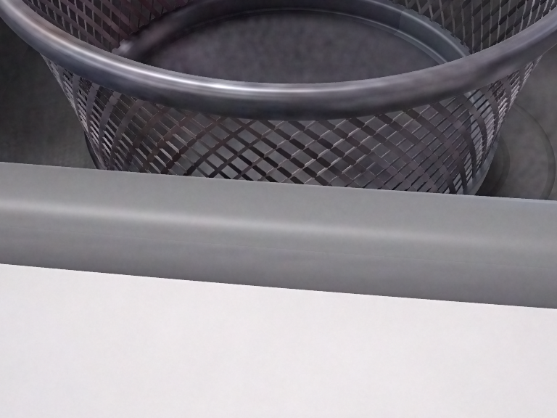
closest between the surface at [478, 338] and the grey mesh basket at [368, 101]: The surface at [478, 338].
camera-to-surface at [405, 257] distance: 11.0 cm.
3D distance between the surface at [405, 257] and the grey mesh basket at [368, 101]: 3.2 cm.
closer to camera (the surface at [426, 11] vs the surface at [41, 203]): The surface at [41, 203].
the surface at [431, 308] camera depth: 11.1 cm.
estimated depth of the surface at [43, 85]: 24.2 cm.
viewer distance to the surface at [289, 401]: 10.3 cm.
